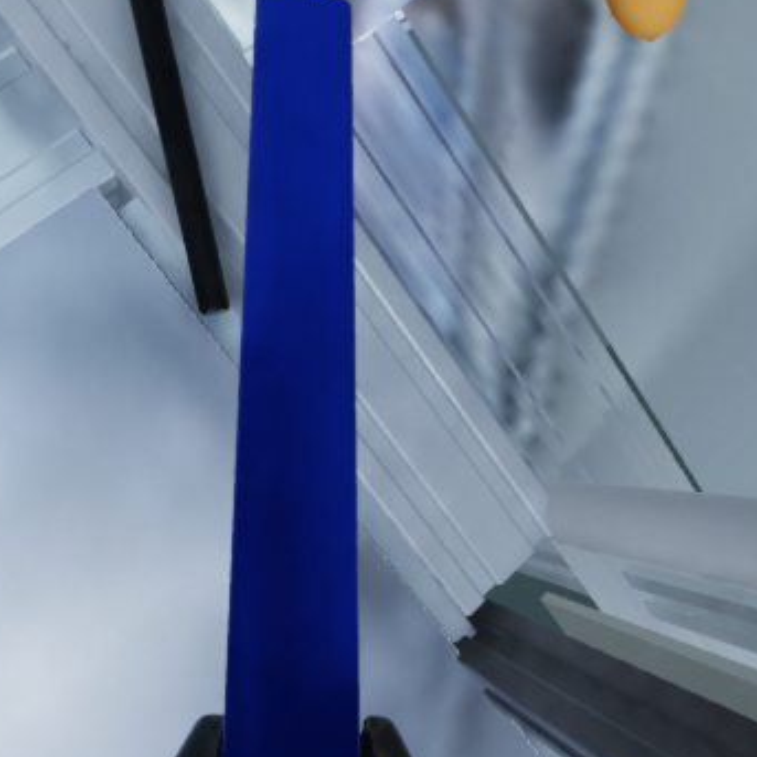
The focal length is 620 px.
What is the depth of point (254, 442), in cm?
8.7
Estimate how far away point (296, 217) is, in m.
0.10
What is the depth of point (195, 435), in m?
0.21
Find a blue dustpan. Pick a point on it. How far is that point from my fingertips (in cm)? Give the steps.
Where the fingertips would meet: at (292, 751), depth: about 9.7 cm
Blue dustpan: at (281, 672), depth: about 8.0 cm
Forward = object depth - fingertip depth = 8.0 - 9.7 = -1.7 cm
Right of the fingertips: about -0.1 cm
Down from the fingertips: about -1.8 cm
Straight-line distance = sqrt(forward^2 + right^2 + down^2) = sqrt((-1.7)^2 + (-0.1)^2 + (-1.8)^2) = 2.5 cm
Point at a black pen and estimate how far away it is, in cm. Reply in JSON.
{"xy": [197, 250], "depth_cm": 20.3}
